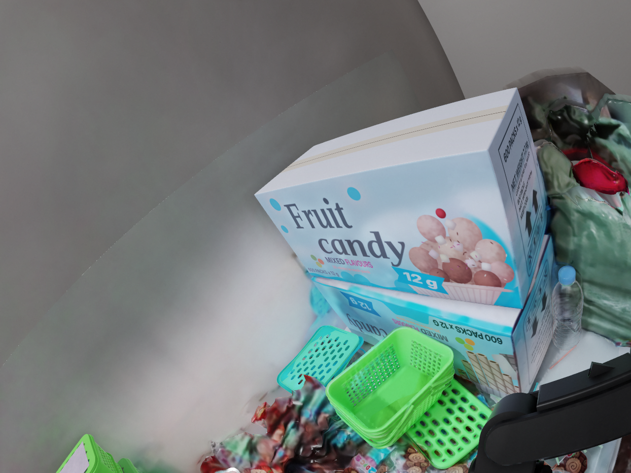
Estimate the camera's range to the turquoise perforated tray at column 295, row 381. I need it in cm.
69.1
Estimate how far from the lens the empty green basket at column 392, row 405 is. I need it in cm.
51.8
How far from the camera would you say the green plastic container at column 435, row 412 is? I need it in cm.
49.9
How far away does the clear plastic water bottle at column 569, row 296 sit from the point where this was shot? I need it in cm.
40.7
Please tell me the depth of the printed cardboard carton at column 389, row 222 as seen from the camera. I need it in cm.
44.4
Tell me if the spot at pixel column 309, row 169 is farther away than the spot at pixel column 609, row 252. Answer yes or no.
Yes.
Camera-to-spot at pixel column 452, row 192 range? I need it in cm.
33.5
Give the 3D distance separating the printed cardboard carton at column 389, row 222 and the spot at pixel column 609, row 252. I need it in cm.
36.6
